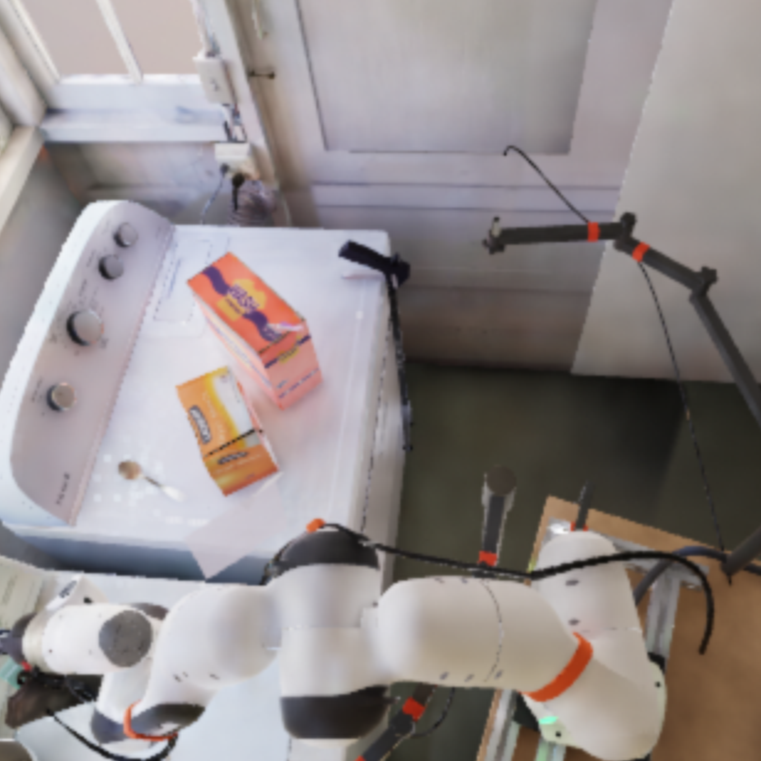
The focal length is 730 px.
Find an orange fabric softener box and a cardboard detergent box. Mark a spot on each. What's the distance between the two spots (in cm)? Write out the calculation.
Orange fabric softener box: at (231, 453), depth ≈ 124.5 cm
Cardboard detergent box: at (248, 302), depth ≈ 130.9 cm
Gap in the image plane ≈ 26.1 cm
Depth gap = 130.9 − 124.5 = 6.4 cm
Total distance = √(gap in the image plane² + depth gap²) = √(26.1² + 6.4²) = 26.9 cm
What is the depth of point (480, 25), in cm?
138.6
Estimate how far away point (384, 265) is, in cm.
151.5
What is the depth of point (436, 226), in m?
1.880
